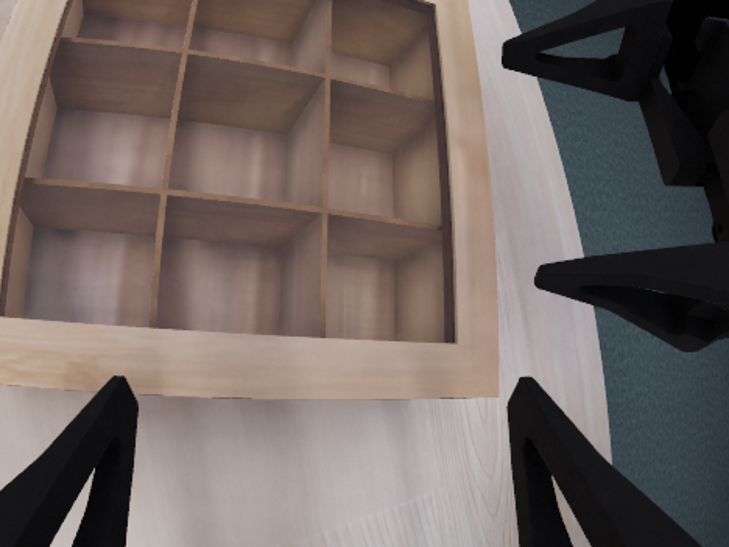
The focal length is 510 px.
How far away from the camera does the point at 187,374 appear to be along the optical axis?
0.554 feet

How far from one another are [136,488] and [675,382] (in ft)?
5.37

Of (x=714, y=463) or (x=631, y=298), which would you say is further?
(x=714, y=463)

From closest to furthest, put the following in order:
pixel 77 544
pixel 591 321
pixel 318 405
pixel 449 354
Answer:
pixel 77 544 < pixel 449 354 < pixel 318 405 < pixel 591 321

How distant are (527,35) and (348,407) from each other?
0.702 ft

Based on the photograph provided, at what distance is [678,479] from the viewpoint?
1.35 m

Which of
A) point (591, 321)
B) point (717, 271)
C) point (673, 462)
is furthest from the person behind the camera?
point (673, 462)

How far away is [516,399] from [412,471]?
19.0 centimetres

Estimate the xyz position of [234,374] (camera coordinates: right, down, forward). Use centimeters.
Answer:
(-4.6, 3.6, 17.6)

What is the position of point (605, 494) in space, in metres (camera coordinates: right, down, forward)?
(0.046, 0.041, 0.082)

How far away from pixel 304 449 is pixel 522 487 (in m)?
0.17

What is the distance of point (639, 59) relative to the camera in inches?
7.74

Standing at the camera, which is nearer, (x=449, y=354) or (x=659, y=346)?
(x=449, y=354)

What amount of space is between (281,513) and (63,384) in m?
0.15

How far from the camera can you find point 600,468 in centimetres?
8.9

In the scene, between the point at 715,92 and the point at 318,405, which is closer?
the point at 715,92

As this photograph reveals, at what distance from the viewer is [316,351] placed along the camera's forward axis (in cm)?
19.1

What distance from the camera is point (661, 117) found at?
0.20 m

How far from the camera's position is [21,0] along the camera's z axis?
164mm

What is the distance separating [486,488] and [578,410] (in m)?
0.10

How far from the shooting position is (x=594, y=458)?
0.302ft

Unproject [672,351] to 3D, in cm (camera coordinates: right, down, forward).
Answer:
(98.7, 23.4, 141.7)

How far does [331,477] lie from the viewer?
0.27 metres
